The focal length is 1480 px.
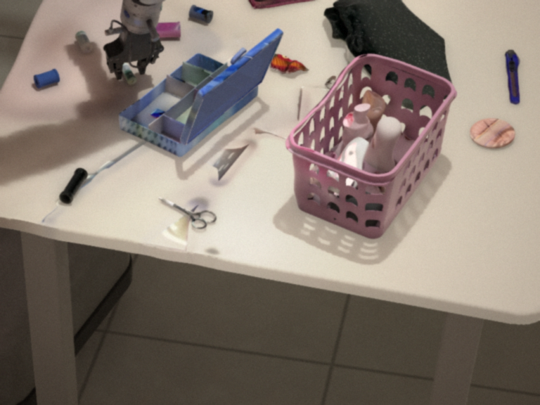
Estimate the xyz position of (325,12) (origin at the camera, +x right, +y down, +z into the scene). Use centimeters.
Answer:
(9.1, -31.3, 244.3)

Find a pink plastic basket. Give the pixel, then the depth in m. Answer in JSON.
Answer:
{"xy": [387, 181], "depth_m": 1.990}

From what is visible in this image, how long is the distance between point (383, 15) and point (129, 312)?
924mm

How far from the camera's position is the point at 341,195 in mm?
2043

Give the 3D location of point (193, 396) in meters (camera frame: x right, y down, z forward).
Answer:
(-0.148, 0.373, 2.846)

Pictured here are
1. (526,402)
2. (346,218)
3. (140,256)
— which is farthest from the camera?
(140,256)

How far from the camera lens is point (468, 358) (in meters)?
2.198

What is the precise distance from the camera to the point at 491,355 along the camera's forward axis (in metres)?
2.958

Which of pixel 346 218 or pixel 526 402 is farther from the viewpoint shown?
pixel 526 402

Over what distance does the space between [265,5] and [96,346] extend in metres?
0.832

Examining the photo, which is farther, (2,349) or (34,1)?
(34,1)

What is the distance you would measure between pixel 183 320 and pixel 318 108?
3.275 feet

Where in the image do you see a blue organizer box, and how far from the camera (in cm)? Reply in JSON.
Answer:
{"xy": [176, 109], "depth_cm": 223.8}

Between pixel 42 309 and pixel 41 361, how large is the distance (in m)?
0.124

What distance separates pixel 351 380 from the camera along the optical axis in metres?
2.893

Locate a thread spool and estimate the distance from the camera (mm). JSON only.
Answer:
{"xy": [87, 46], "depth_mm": 2366}

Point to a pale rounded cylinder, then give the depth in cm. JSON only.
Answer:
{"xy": [383, 146], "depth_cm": 213.0}

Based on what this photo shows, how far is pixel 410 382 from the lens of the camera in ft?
9.502

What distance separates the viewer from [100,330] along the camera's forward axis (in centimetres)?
296.1

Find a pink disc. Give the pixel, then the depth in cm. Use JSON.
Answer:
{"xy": [481, 132], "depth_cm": 225.9}

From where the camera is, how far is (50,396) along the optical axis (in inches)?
97.43

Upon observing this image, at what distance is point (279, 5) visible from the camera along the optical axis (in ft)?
8.157
